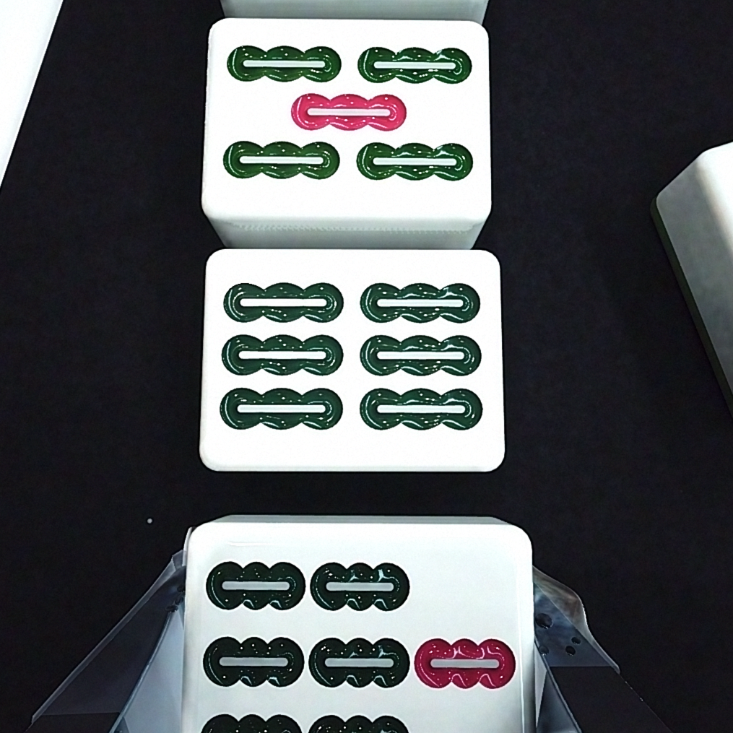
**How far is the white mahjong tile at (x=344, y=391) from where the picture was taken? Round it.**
Roughly 10 centimetres from the viewpoint.

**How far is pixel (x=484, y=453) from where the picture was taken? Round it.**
Roughly 10 centimetres from the viewpoint.

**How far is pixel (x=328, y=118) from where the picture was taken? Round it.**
Roughly 11 centimetres from the viewpoint.

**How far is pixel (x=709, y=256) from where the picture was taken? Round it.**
Roughly 11 centimetres from the viewpoint.

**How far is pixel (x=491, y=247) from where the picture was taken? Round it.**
Roughly 13 centimetres from the viewpoint.

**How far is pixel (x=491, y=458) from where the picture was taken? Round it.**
Roughly 10 centimetres from the viewpoint.

